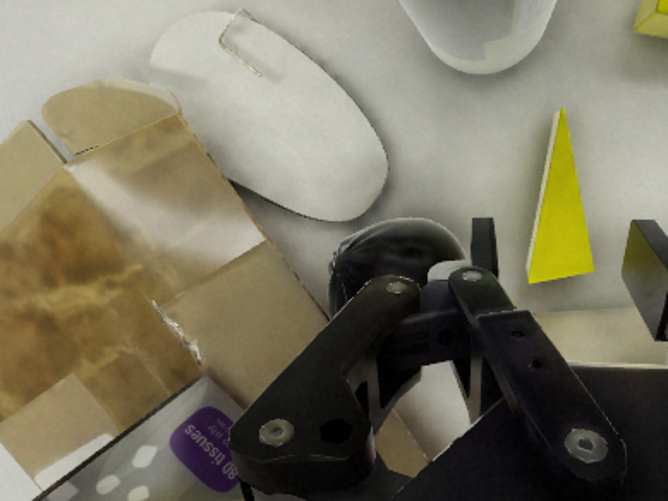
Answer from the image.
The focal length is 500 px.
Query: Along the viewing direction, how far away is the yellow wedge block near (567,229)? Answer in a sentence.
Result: The range from the camera to the yellow wedge block near (567,229) is 16.9 cm.
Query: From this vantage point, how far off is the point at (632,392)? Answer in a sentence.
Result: Relative to the camera, the point at (632,392) sits at a depth of 8.2 cm.
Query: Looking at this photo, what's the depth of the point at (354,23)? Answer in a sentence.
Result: In this image, the depth of the point at (354,23) is roughly 20.9 cm.
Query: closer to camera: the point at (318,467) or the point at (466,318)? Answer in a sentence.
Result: Of the point at (318,467) and the point at (466,318), the camera is closer to the point at (318,467).
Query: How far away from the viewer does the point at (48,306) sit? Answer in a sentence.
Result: The depth of the point at (48,306) is 21.6 cm.
